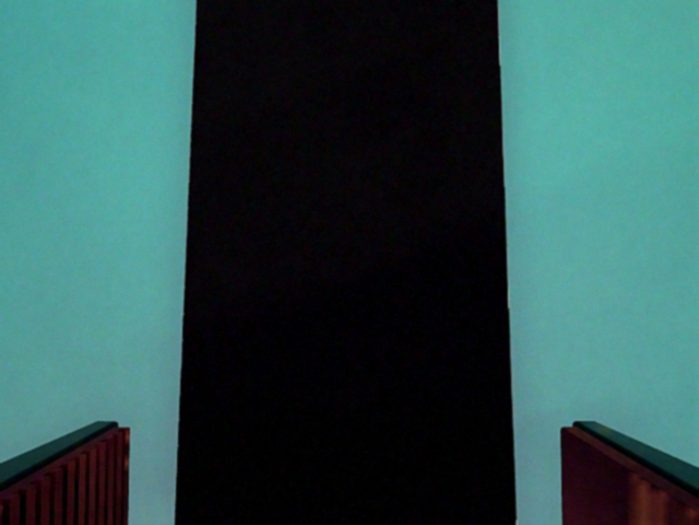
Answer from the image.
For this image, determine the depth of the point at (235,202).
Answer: 13.9 centimeters.
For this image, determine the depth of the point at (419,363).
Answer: 13.4 centimeters.
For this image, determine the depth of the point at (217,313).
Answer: 13.6 centimeters.
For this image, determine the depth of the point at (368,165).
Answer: 14.0 centimeters.
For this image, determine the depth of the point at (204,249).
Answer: 13.8 centimeters.
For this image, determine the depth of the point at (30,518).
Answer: 8.4 centimeters.
